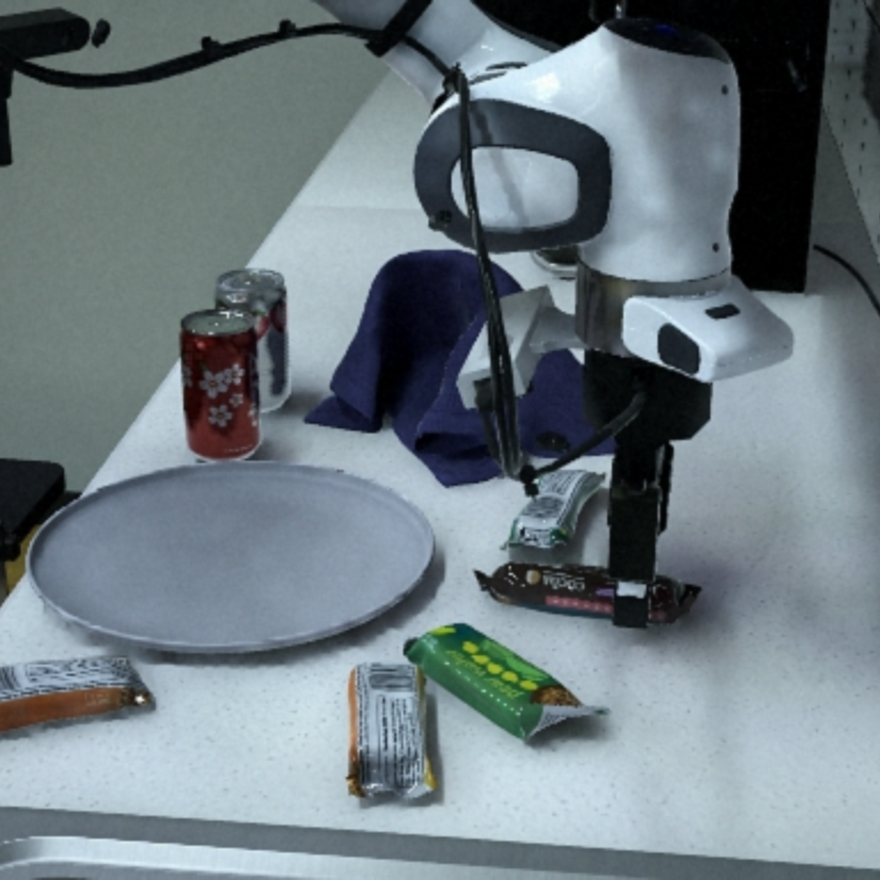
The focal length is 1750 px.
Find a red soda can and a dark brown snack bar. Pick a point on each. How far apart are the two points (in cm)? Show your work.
Red soda can: pixel (223, 402), depth ~ 128.3 cm
Dark brown snack bar: pixel (590, 590), depth ~ 108.5 cm
Offset across the image ~ 27.9 cm
Depth offset = 128.3 - 108.5 = 19.8 cm
Total distance = sqrt(offset across the image**2 + depth offset**2) = sqrt(27.9**2 + 19.8**2) = 34.2 cm
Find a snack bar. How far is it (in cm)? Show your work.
Position in the image: (42, 681)
Opposite edges: (28, 662), (42, 721)
Size in the image = sqrt((42 - 28)**2 + (721 - 662)**2) = 61 px
Real size ~ 3.6 cm
Depth = focal length * real size / size in the image = 1750 * 3.6 / 61 = 103.3 cm
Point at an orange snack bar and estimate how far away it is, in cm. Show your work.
Position in the image: (372, 761)
Opposite edges: (348, 728), (426, 730)
Size in the image = sqrt((426 - 348)**2 + (730 - 728)**2) = 78 px
Real size ~ 4.1 cm
Depth = focal length * real size / size in the image = 1750 * 4.1 / 78 = 92.0 cm
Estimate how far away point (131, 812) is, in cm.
90.8
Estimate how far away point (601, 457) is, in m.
1.32
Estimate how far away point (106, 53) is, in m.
2.80
